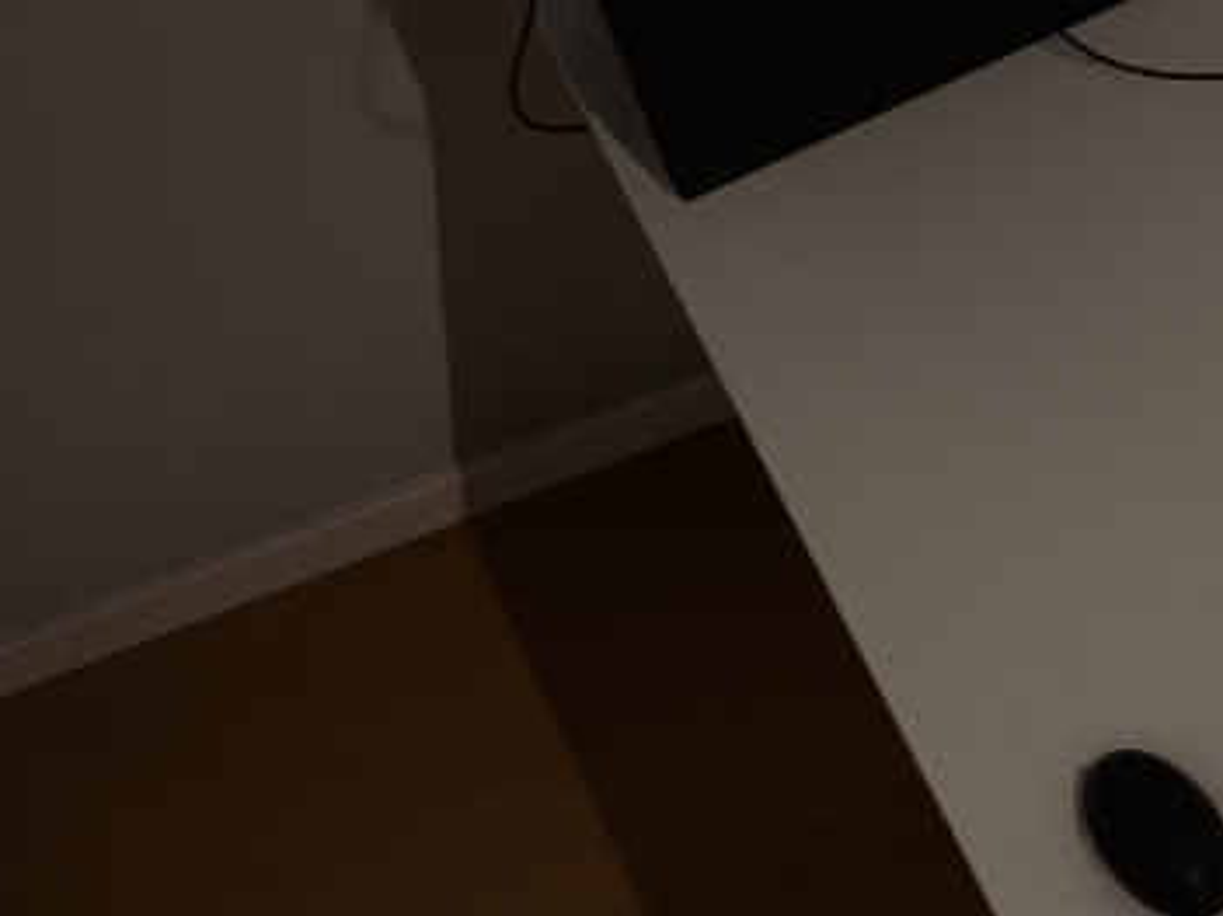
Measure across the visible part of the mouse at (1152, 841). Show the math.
True size ≈ 6.1 cm
Endpoints: (1115, 879), (1203, 791)
Size in pixels = √((1203 - 1115)² + (879 - 791)²) = 124 px
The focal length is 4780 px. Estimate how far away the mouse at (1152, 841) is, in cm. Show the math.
Depth = focal length × true size / size in pixels = 4780 × 6.1 / 124 = 235.1 cm
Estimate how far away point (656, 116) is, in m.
2.565
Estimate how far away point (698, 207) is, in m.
2.632
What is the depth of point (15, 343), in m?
3.152
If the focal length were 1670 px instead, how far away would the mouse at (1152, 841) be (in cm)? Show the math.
Depth = focal length × true size / size in pixels = 1670 × 6.1 / 124 = 82.2 cm
